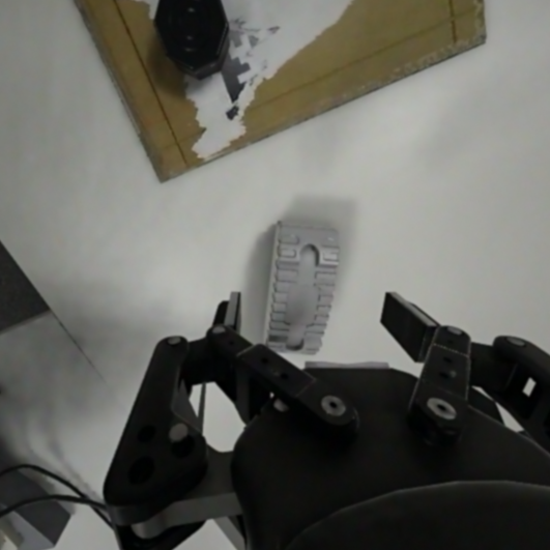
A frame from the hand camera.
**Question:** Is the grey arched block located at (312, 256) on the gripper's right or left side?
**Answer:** right

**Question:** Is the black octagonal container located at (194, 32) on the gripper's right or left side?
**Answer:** left

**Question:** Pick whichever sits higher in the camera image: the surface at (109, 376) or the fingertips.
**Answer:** the fingertips

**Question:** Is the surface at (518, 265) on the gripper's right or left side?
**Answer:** right

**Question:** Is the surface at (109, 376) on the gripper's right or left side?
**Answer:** left

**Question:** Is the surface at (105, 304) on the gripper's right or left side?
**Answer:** left

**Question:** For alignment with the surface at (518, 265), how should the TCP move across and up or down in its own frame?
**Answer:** 243 millimeters to the right, 11 millimeters down

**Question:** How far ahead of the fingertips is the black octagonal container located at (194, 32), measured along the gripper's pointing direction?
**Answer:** 66 millimeters

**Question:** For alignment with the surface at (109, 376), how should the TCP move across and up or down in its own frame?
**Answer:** 225 millimeters to the left, 168 millimeters down

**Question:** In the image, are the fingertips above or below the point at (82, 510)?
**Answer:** above

